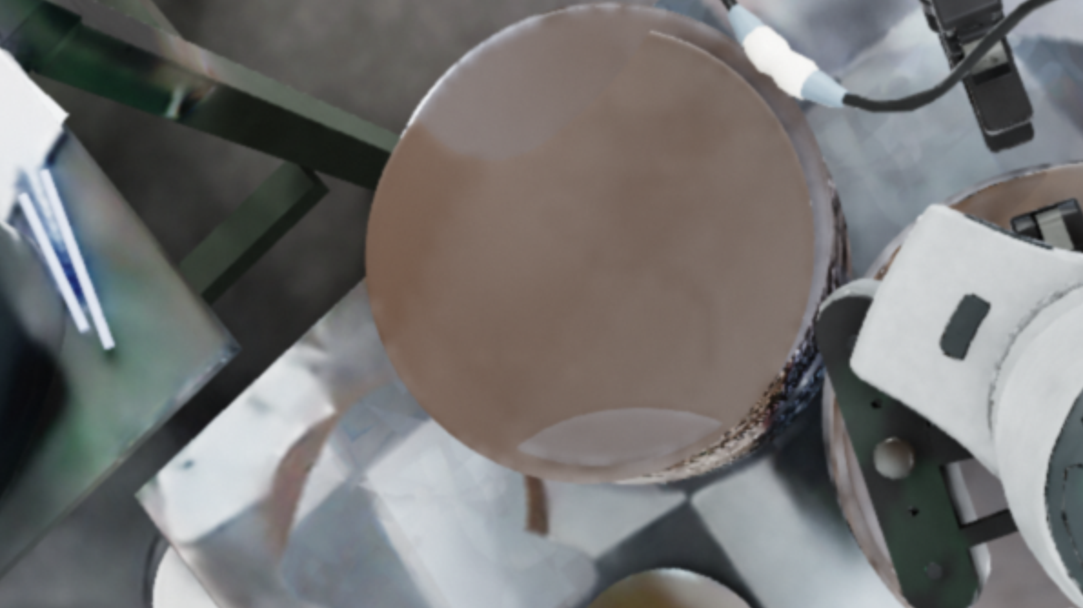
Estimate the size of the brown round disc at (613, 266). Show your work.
True size ≈ 23.0 cm
Edges: (386, 351), (809, 193)
Apparent size = √((809 - 386)² + (351 - 193)²) = 452 px
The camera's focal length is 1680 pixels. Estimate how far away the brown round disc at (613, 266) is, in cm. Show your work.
Distance from the camera = focal length × true size / apparent size = 1680 × 23.0 / 452 = 85.5 cm
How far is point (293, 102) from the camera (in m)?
1.541
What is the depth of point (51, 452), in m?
1.097
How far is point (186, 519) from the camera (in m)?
1.026
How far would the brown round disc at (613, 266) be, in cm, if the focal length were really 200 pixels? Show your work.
Distance from the camera = focal length × true size / apparent size = 200 × 23.0 / 452 = 10.2 cm
